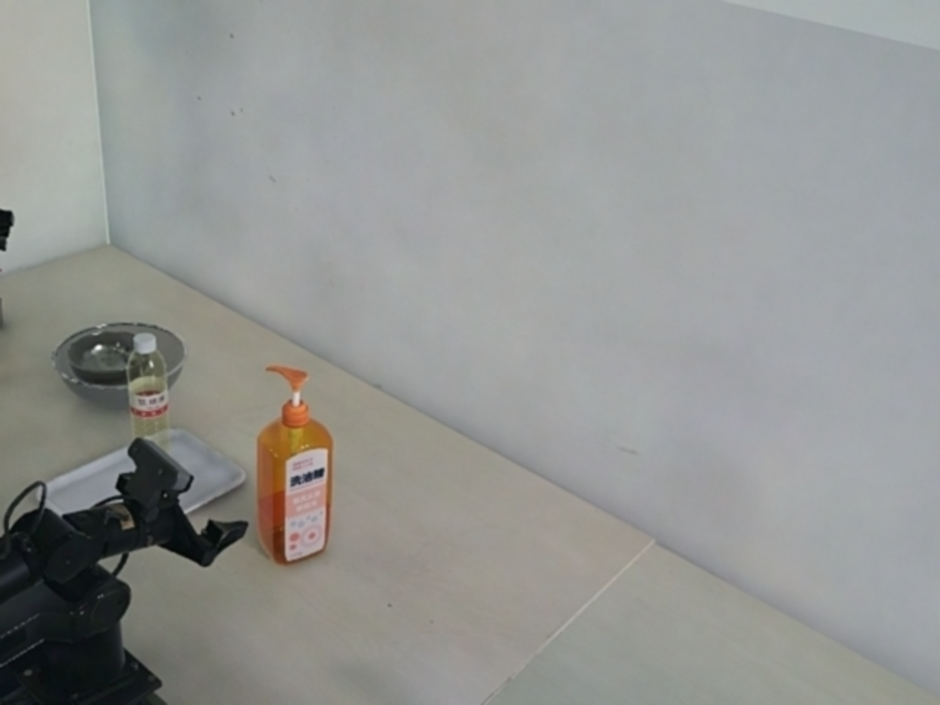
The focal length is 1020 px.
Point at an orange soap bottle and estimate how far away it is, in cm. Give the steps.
Pixel: (301, 526)
Edges: (257, 465), (331, 465)
Size in pixels = 331 − 257 = 74 px
True size ≈ 9.9 cm
Depth = focal length × true size ÷ size in pixels = 1020 × 9.9 ÷ 74 = 136.5 cm
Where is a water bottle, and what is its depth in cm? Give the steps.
Pixel: (147, 395)
Edges: (129, 395), (167, 393)
Size in pixels = √((167 − 129)² + (395 − 393)²) = 38 px
True size ≈ 5.4 cm
Depth = focal length × true size ÷ size in pixels = 1020 × 5.4 ÷ 38 = 144.9 cm
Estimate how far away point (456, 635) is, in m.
1.34
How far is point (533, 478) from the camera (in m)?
1.66
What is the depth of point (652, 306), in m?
1.41
